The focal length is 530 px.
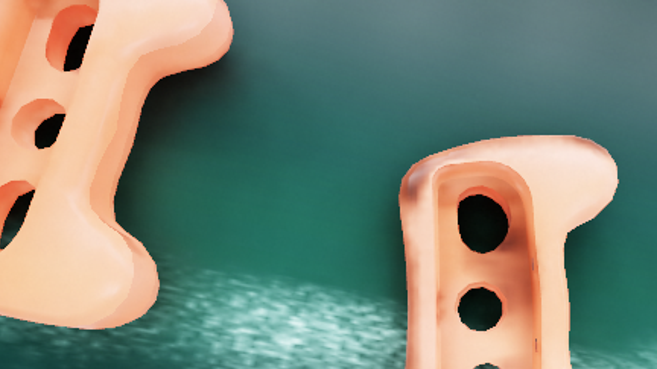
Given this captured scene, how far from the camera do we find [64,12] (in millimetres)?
250

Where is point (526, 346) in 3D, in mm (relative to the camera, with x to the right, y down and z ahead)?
(79, 65, 192)

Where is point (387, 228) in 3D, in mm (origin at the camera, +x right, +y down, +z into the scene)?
(28, 20, 230)

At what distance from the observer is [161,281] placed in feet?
0.75

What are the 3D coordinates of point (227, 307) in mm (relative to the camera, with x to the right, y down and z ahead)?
(-37, 52, 223)

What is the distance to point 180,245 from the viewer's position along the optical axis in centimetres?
23.2

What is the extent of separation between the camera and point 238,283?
22.6 cm

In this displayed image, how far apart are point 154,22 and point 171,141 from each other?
4.8 cm

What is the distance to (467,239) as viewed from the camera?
0.744 feet

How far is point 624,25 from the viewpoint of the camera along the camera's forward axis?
25.7cm

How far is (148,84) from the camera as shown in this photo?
0.763ft

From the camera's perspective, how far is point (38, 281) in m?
0.19

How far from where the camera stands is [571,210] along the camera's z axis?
0.632 feet
